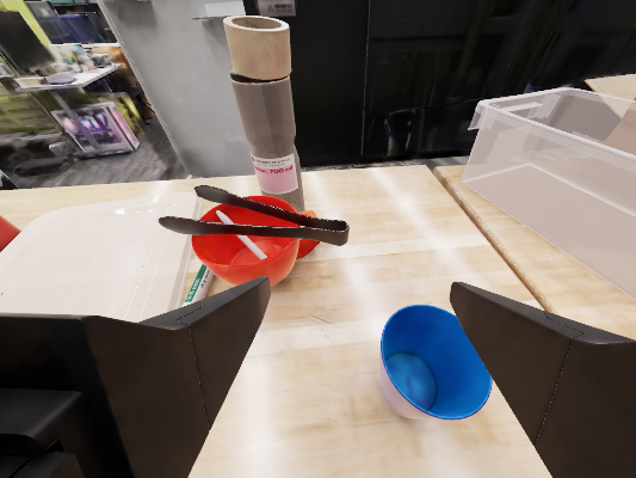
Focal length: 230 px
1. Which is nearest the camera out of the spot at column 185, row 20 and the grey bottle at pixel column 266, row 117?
Looks like the grey bottle at pixel column 266, row 117.
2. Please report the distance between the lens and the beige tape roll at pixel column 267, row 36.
I'd estimate 22.3cm.
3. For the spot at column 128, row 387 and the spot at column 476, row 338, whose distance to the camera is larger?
The spot at column 476, row 338 is the more distant one.
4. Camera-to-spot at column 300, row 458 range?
20.6cm, roughly.
